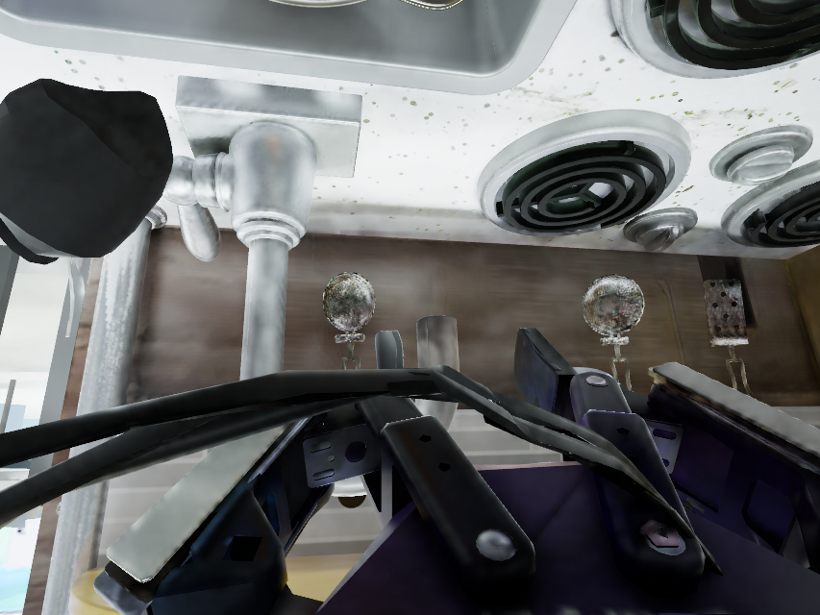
[INFO] up/down move to align with the tap lever at (188, 176) (tool frame): 51 mm up.
[INFO] the hob knob at (750, 174) vertical offset from gripper line, gripper frame: 46 mm up.
[INFO] the round utensil at (347, 304) L-R distance from jaws: 45 mm left.
